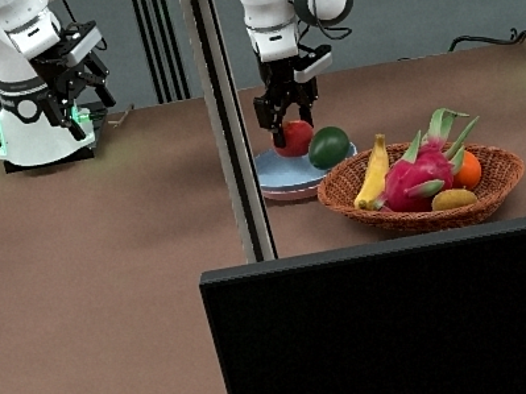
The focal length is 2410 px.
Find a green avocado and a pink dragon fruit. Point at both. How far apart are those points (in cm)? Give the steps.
Green avocado: pixel (326, 148), depth ~ 412.7 cm
Pink dragon fruit: pixel (402, 187), depth ~ 385.9 cm
Difference across the image ~ 12.3 cm
Depth difference = 412.7 - 385.9 = 26.8 cm
Distance = sqrt(difference across the image**2 + depth difference**2) = sqrt(12.3**2 + 26.8**2) = 29.5 cm
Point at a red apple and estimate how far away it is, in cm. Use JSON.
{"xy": [301, 141], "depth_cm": 417.0}
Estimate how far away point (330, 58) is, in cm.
410.6
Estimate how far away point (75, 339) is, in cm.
382.5
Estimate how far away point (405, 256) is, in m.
2.817
